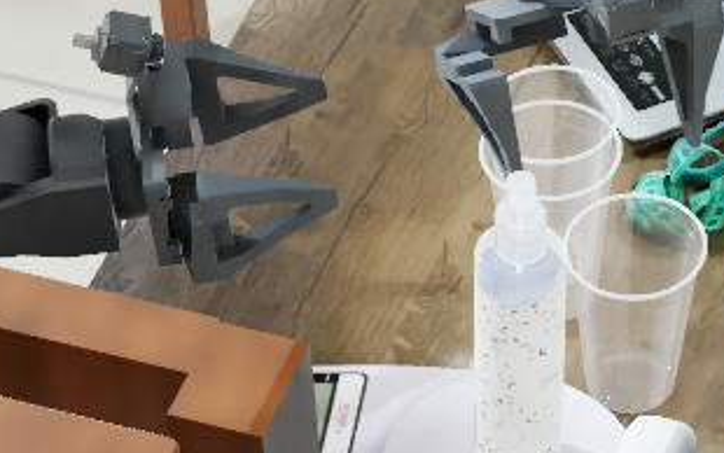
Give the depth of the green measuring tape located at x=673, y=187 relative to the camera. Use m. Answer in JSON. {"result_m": 2.10}
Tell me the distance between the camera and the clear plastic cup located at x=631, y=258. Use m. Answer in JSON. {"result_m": 1.99}
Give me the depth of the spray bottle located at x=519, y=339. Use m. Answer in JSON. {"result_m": 1.83}
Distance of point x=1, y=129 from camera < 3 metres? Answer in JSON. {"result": true}
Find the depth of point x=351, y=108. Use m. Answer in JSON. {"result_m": 2.19}
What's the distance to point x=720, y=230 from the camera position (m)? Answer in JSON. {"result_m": 2.10}
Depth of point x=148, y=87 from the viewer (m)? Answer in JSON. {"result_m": 1.97}
